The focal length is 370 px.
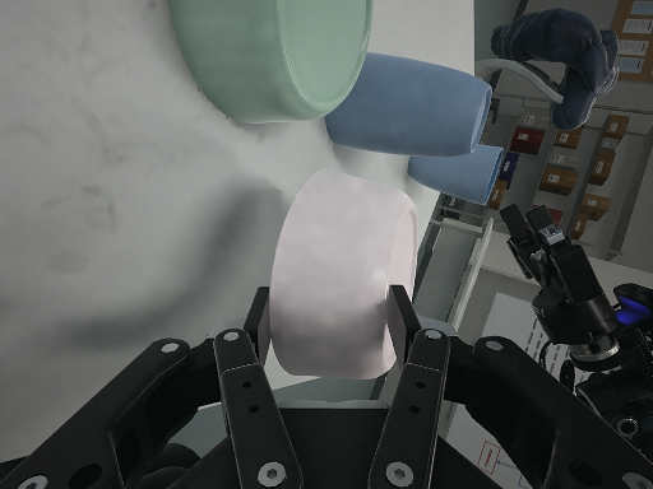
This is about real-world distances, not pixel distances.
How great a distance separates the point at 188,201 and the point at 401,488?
169 mm

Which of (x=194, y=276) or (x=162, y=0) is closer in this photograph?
(x=162, y=0)

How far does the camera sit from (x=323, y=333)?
158 mm

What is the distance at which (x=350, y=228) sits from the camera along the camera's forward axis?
15.9cm

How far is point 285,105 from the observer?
178 millimetres

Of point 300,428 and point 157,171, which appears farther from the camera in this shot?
point 157,171

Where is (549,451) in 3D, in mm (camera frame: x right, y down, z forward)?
(62, 58, 104)

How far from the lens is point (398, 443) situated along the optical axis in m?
0.080

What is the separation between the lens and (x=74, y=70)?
134mm

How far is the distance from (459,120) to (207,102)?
0.162m

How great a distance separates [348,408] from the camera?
0.099 meters

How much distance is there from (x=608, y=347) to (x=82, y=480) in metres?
0.507

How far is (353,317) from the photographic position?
0.503 ft

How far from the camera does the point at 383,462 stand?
0.076 meters

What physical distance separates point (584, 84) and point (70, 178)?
1.243m

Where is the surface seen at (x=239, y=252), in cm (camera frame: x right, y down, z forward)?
(-5.9, 0.6, 24.8)

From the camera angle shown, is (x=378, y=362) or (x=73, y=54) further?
(x=378, y=362)

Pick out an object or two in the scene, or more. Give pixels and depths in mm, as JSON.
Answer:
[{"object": "chair", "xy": [597, 50], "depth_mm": 939}, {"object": "pink bowl", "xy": [356, 241], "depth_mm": 156}, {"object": "blue cup", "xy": [390, 85], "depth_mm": 260}]
